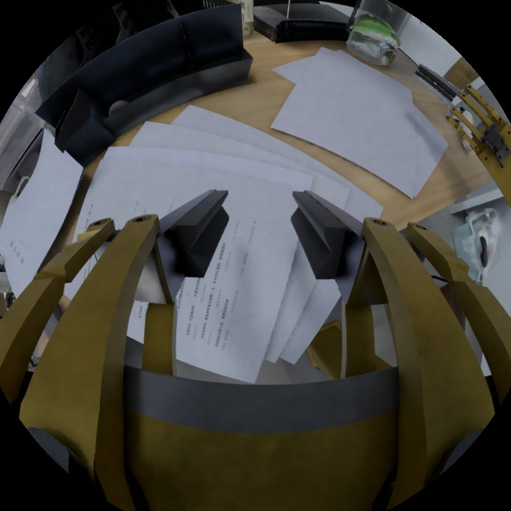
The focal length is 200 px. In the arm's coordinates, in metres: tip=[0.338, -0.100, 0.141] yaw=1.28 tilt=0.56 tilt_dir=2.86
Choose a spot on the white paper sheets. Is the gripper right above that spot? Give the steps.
White paper sheets: pixel (328, 90)
Going straight down, the gripper lands at: (259, 227)
Gap right in the picture ≈ 0.104 m
Gap up in the picture ≈ 0.228 m
Picture right, in the arm's axes = (cos(yaw), sin(yaw)) = (cos(1.28), sin(1.28)) = (0.287, 0.958)
Picture up, in the arm's axes = (-sin(yaw), cos(yaw)) = (-0.958, 0.287)
Move = gap right * picture right + gap up * picture up = 0.104 * (0.287, 0.958) + 0.228 * (-0.958, 0.287) = (-0.189, 0.165) m
New position = tip + move = (0.338, -0.100) + (-0.189, 0.165) = (0.149, 0.065) m
Distance to move = sqrt((-0.189)^2 + 0.165^2) = 0.251 m
Lined up (within 0.02 m)? 0.251 >= 0.02, so no
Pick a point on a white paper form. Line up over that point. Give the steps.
White paper form: pixel (209, 119)
Going straight down, the gripper lands at: (259, 227)
Gap right in the picture ≈ -0.067 m
Gap up in the picture ≈ 0.151 m
Picture right, in the arm's axes = (cos(yaw), sin(yaw)) = (cos(1.28), sin(1.28)) = (0.287, 0.958)
Picture up, in the arm's axes = (-sin(yaw), cos(yaw)) = (-0.958, 0.287)
Move = gap right * picture right + gap up * picture up = -0.067 * (0.287, 0.958) + 0.151 * (-0.958, 0.287) = (-0.164, -0.021) m
New position = tip + move = (0.338, -0.100) + (-0.164, -0.021) = (0.174, -0.121) m
Distance to move = sqrt((-0.164)^2 + (-0.021)^2) = 0.165 m
Lined up already (within 0.02 m)? 0.165 >= 0.02, so no
